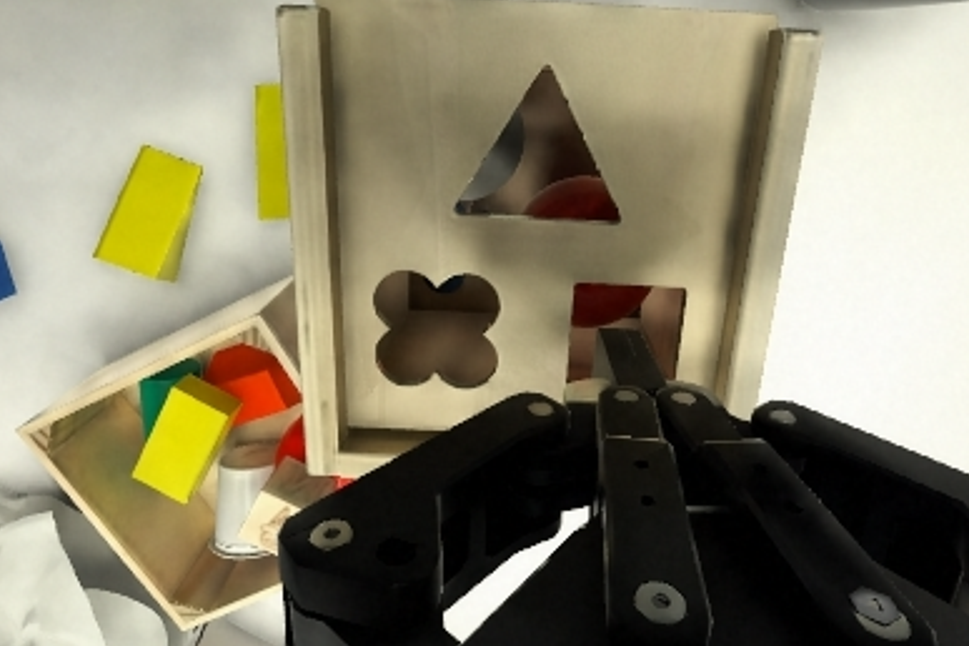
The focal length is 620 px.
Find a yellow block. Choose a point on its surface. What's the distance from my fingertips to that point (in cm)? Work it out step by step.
Where the fingertips would meet: pixel (615, 361), depth ≈ 17.4 cm
Yellow block: pixel (128, 231), depth ≈ 30.1 cm
Forward = object depth − fingertip depth = 30.1 − 17.4 = 12.7 cm
Right of the fingertips ≈ -21.6 cm
Down from the fingertips ≈ -4.6 cm
Distance = √(forward² + right² + down²) = √(12.7² + (-21.6)² + (-4.6)²) = 25.5 cm
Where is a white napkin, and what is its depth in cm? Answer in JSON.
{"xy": [3, 619], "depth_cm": 32.0}
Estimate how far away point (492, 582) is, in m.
0.386
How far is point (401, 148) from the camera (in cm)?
17.8
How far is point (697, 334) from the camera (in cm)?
19.5
